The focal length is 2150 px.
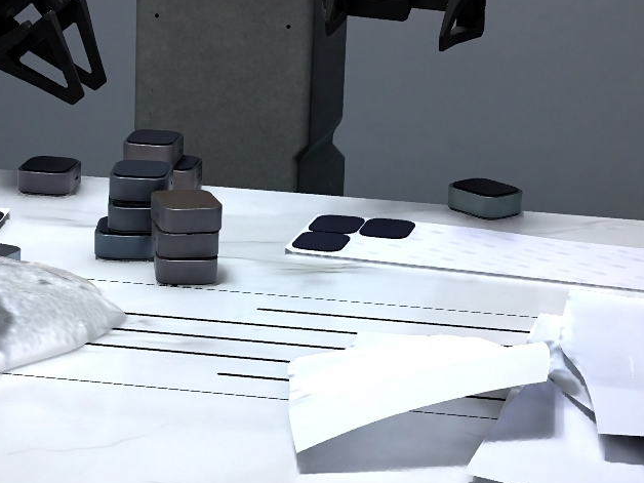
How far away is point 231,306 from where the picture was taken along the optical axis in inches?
61.80

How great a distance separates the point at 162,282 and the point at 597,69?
7.307ft

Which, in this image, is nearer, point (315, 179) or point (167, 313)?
point (167, 313)

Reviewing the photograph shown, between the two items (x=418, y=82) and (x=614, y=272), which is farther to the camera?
(x=418, y=82)

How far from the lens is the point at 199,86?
7.042 feet

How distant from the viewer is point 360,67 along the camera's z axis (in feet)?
12.581

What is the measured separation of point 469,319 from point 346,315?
0.090 metres

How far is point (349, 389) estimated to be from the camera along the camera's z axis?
1352 millimetres

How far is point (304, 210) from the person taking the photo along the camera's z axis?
6.022ft

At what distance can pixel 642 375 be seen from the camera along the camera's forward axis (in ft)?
4.484

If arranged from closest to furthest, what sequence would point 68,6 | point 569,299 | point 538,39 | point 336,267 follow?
point 569,299
point 336,267
point 68,6
point 538,39

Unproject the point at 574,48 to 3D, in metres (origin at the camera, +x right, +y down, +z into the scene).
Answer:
(0.439, -0.335, 3.732)

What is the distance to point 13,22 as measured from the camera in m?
1.856

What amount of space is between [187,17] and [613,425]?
960 millimetres

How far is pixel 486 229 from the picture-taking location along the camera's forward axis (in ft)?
5.912

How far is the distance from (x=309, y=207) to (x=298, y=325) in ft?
1.070

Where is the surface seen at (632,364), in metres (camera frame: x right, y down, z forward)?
(0.200, 0.079, 1.386)
